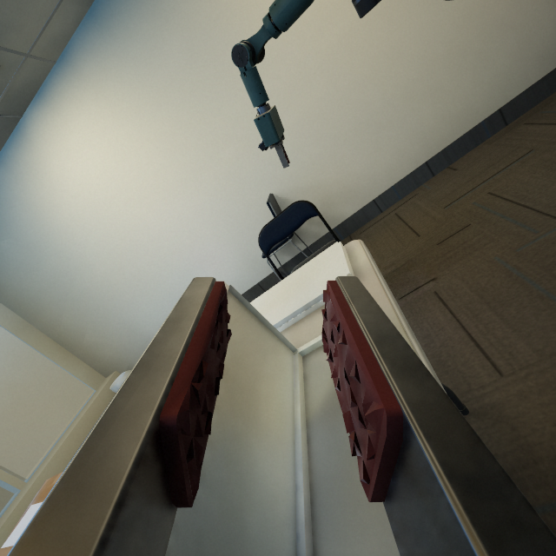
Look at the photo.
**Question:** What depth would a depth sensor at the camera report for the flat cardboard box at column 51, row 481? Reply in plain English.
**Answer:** The picture puts the flat cardboard box at column 51, row 481 at a depth of 98.3cm.

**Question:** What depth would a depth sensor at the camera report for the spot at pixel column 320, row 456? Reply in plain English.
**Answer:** The picture puts the spot at pixel column 320, row 456 at a depth of 45.3cm.

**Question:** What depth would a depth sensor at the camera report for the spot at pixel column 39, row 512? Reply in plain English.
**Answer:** The picture puts the spot at pixel column 39, row 512 at a depth of 2.5cm.

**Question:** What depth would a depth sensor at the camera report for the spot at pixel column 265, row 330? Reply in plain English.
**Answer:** The picture puts the spot at pixel column 265, row 330 at a depth of 63.5cm.

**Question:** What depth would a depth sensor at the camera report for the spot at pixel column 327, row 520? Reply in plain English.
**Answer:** The picture puts the spot at pixel column 327, row 520 at a depth of 37.7cm.

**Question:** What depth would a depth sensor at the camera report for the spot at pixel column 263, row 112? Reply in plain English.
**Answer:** The picture puts the spot at pixel column 263, row 112 at a depth of 80.5cm.

